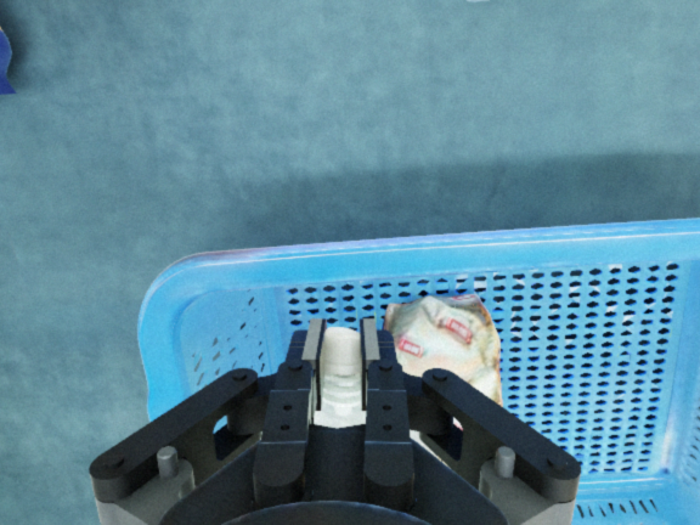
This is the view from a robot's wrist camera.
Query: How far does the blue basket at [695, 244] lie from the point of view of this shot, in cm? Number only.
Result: 20.9
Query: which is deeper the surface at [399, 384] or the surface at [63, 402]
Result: surface at [63, 402]
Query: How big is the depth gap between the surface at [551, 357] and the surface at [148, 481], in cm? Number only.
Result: 21.0
